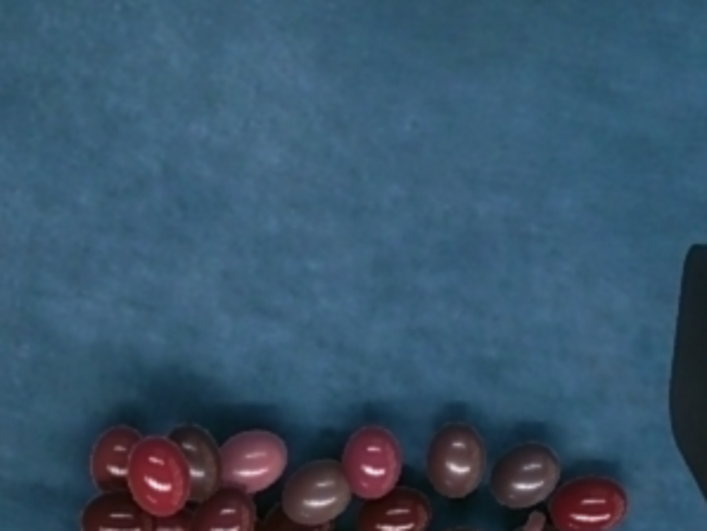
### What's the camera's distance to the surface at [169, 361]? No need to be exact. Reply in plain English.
Its depth is about 0.42 meters.

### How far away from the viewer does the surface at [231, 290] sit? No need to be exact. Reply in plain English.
Close to 0.41 meters.

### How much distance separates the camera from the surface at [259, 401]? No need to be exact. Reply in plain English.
0.42 meters from the camera.

